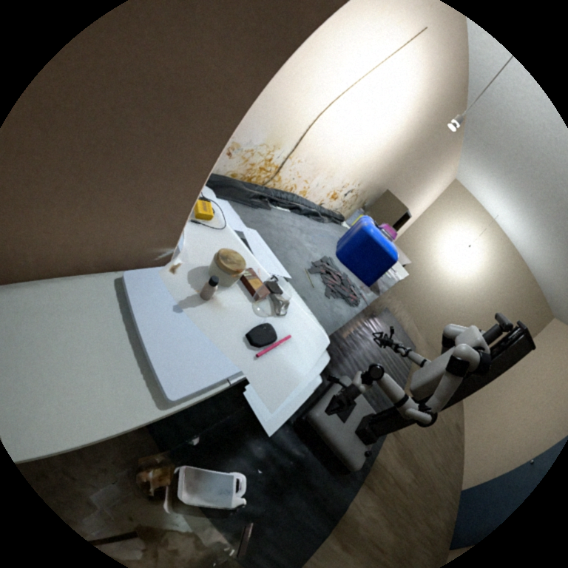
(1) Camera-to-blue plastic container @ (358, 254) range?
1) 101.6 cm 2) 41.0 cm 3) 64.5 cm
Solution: 1
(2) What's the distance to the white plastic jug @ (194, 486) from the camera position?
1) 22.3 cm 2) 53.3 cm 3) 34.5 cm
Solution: 2
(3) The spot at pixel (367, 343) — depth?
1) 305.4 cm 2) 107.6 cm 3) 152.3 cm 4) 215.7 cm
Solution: 4
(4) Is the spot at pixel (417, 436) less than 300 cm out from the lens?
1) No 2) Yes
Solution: 2
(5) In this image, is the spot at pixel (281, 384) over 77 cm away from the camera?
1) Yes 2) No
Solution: 2
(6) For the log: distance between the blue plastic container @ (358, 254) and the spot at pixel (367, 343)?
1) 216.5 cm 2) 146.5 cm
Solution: 2
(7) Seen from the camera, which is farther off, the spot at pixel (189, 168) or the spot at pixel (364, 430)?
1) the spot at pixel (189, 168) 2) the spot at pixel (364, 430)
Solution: 2
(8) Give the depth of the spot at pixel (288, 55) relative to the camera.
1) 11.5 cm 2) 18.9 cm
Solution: 2
